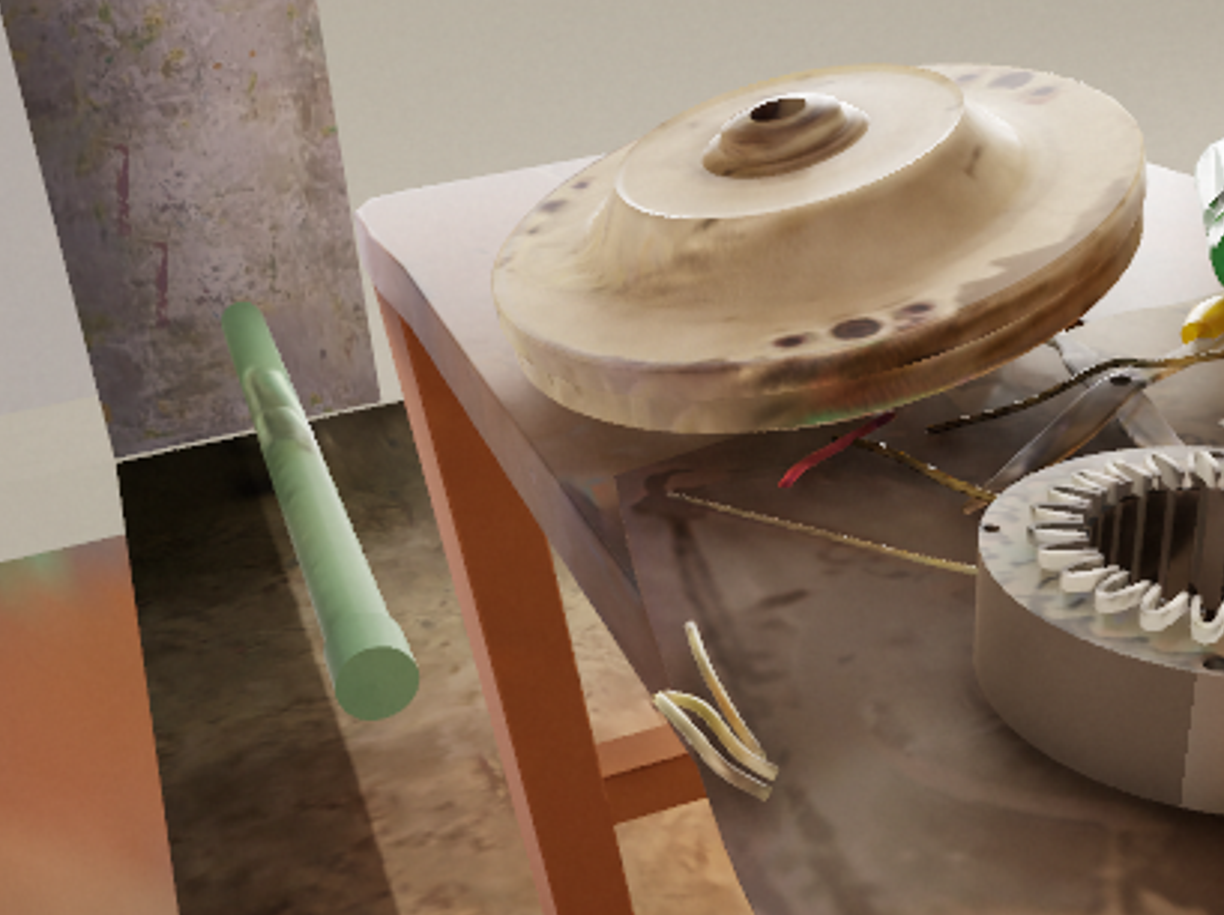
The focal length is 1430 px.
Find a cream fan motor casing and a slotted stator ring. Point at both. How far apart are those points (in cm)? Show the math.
Cream fan motor casing: pixel (902, 177), depth ≈ 39.7 cm
Slotted stator ring: pixel (1144, 524), depth ≈ 30.6 cm
Gap across the image ≈ 9.8 cm
Depth gap = 39.7 − 30.6 = 9.1 cm
Total distance = √(gap across the image² + depth gap²) = √(9.8² + 9.1²) = 13.4 cm
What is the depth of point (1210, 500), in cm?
30.3
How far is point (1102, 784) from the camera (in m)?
0.268
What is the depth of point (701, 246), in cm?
41.0
